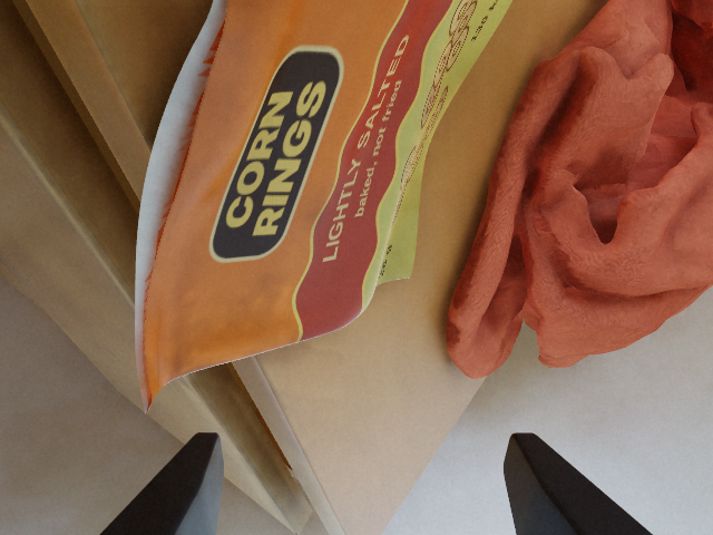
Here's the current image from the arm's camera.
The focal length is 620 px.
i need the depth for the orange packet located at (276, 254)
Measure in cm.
17.0 centimetres
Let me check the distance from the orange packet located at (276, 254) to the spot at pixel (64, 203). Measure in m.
0.063 metres
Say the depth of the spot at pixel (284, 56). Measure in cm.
12.6 centimetres
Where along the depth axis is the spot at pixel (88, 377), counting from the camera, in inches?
23.4 inches
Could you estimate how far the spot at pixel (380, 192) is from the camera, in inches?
7.4 inches
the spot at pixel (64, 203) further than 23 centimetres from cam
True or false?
false
